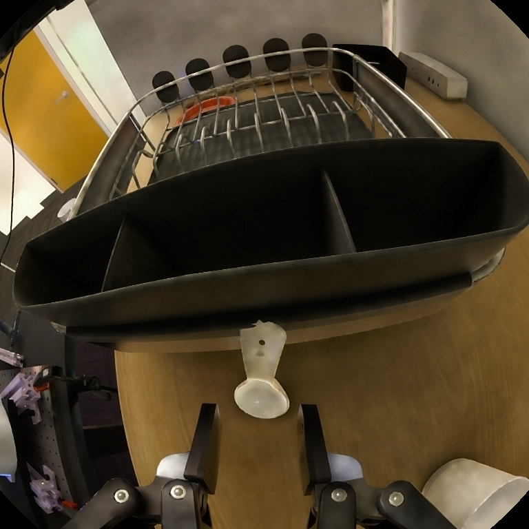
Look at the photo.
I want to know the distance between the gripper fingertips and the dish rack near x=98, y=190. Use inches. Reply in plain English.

Straight-line range from the fingertips to the dish rack near x=98, y=190: 10.1 inches.

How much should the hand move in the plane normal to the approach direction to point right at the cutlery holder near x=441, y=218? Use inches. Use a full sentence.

To line the gripper up with the cutlery holder near x=441, y=218 in its own frame, it should move 4.4 inches to the right and 3.3 inches up.

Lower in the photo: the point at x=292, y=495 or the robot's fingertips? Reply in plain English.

The point at x=292, y=495 is lower in the photo.

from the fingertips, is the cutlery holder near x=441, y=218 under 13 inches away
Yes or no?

Yes.

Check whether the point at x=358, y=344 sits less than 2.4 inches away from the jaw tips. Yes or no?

No.

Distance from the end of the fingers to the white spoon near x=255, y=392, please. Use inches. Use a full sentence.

The gap from the gripper tips to the white spoon is around 3.6 inches.

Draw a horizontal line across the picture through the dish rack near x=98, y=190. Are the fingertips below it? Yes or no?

Yes.

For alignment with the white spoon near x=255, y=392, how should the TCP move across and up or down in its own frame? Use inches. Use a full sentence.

To line the gripper up with the white spoon near x=255, y=392 in its own frame, it should move 0.2 inches to the left and 2.5 inches down.

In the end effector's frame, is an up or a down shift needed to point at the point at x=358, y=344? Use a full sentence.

In gripper coordinates, pointing straight at the point at x=358, y=344 requires the gripper to move down.

